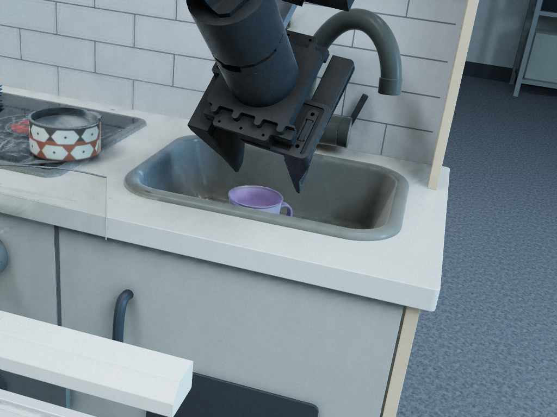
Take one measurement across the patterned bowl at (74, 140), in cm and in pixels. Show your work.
Real size: about 6.2 cm
Endpoints: (29, 140), (100, 141)
Apparent size = sqrt((100 - 29)^2 + (141 - 140)^2) = 71 px
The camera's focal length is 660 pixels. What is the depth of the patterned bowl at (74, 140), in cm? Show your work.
Depth = focal length * real size / apparent size = 660 * 6.2 / 71 = 57.6 cm
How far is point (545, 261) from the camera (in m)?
1.998
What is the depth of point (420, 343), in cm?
152.4
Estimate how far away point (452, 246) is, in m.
2.029
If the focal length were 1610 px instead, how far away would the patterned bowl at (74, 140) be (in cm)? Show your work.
Depth = focal length * real size / apparent size = 1610 * 6.2 / 71 = 140.6 cm
